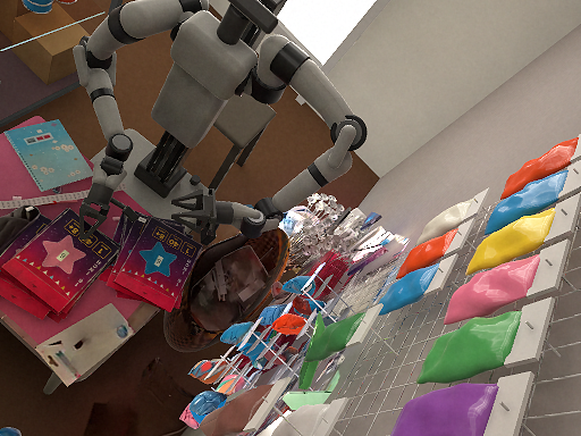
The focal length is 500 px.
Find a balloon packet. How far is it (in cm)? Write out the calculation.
Location: (49, 266)
Edges: (38, 235), (87, 283)
Apparent size = √((87 − 38)² + (283 − 235)²) = 69 px
True size ≈ 17.2 cm
Distance from the camera = focal length × true size / apparent size = 500 × 17.2 / 69 = 124.6 cm
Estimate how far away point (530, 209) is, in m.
0.860
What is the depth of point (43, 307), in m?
1.232
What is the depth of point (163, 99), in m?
1.447
